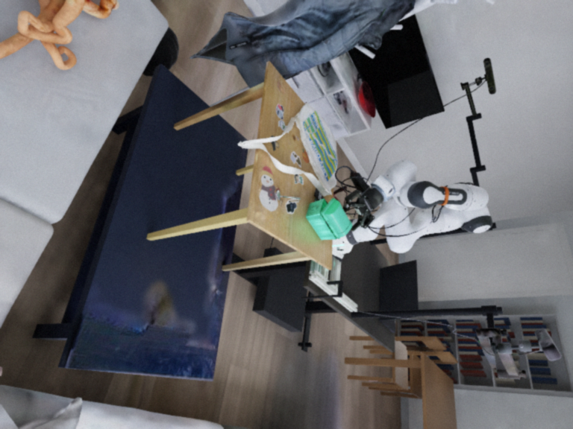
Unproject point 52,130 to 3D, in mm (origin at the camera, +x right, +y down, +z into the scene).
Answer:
(-709, -255, 1090)

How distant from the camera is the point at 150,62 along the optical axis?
5.977ft

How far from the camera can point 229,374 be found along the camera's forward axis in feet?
6.977

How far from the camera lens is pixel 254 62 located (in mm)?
1399

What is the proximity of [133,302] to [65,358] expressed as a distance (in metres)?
0.253

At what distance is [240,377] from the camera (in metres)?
2.201

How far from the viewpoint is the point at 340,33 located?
4.136 ft

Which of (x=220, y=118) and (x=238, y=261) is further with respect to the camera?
(x=238, y=261)

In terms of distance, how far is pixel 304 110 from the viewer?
136.7cm

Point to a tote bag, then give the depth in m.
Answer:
(325, 167), 1.455 m

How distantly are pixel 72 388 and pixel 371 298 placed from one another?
159.6 cm

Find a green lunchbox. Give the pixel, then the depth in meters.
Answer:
[313, 214], 1.230 meters

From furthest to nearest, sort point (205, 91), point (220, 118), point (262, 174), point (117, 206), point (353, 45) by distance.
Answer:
point (205, 91) → point (220, 118) → point (353, 45) → point (117, 206) → point (262, 174)

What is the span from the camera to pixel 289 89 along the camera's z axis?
4.338 ft

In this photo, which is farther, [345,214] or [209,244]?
[209,244]

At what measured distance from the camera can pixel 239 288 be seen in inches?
91.65

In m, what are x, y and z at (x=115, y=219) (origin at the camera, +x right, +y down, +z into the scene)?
(-0.580, 0.016, 1.217)

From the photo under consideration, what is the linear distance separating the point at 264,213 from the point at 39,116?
0.726 meters

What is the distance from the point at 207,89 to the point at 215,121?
0.781 metres
